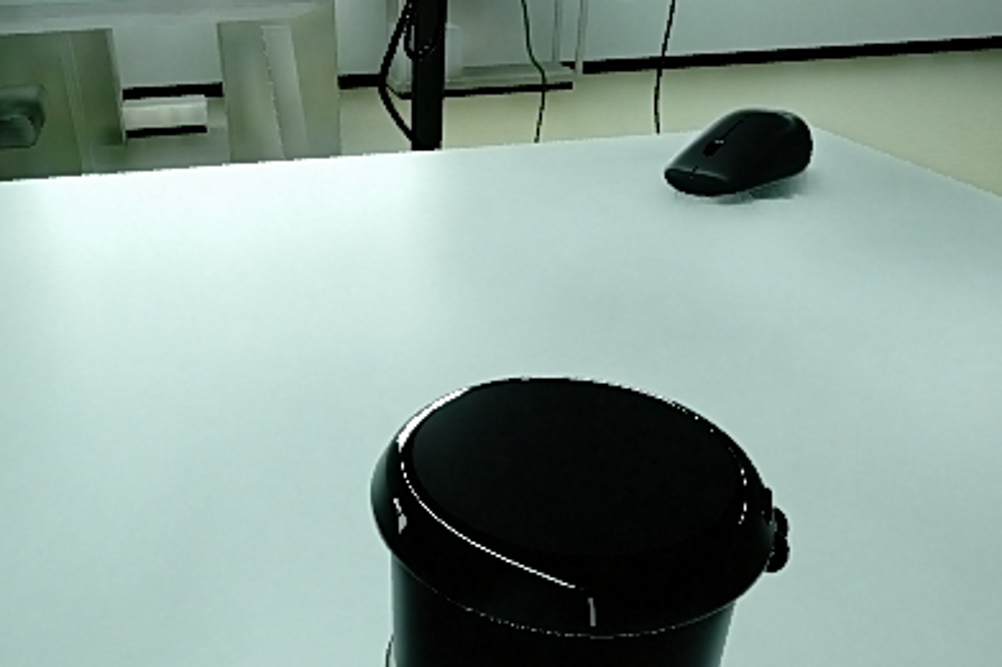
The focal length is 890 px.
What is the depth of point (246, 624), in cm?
22.6
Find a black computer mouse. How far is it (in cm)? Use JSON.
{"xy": [770, 134], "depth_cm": 50.8}
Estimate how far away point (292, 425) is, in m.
0.31
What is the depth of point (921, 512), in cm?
25.9
